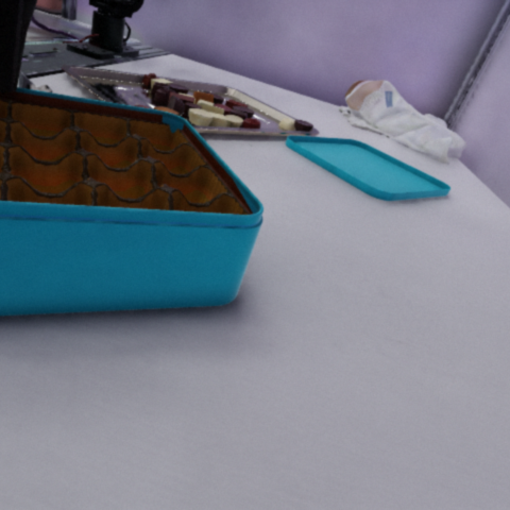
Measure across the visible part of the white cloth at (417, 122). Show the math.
Actual size ≈ 27.7 cm
Endpoints: (345, 93), (466, 143)
Size in the image = sqrt((466 - 345)^2 + (143 - 93)^2) = 131 px
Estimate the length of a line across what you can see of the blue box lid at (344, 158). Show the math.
Actual size ≈ 20.0 cm
Endpoints: (299, 136), (424, 197)
Size in the image = sqrt((424 - 299)^2 + (197 - 136)^2) = 139 px
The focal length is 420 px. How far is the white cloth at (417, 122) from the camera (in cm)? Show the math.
Distance = focal length * actual size / size in the image = 420 * 27.7 / 131 = 88.8 cm
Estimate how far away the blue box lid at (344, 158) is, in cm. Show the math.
Distance = focal length * actual size / size in the image = 420 * 20.0 / 139 = 60.4 cm
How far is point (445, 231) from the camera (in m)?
0.47
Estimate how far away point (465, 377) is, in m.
0.25
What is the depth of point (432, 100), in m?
1.04
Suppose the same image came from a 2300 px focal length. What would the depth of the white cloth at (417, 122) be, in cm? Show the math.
Distance = focal length * actual size / size in the image = 2300 * 27.7 / 131 = 486.3 cm
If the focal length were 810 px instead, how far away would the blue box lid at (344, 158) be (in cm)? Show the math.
Distance = focal length * actual size / size in the image = 810 * 20.0 / 139 = 116.5 cm
